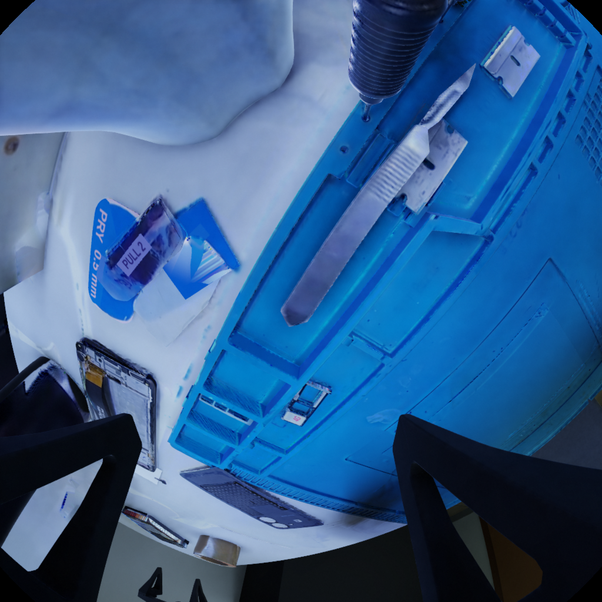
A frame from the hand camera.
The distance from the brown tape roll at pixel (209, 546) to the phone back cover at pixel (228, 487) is 11 inches.
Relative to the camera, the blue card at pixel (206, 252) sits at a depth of 5 inches.
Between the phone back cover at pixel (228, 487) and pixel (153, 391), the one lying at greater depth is the phone back cover at pixel (228, 487).
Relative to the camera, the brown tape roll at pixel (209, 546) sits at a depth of 13 inches.
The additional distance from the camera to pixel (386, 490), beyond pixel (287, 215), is 4 inches.
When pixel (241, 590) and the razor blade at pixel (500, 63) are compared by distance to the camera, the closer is the razor blade at pixel (500, 63).
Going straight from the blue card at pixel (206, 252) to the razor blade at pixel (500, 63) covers 6 inches.
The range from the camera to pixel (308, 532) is 11 inches.
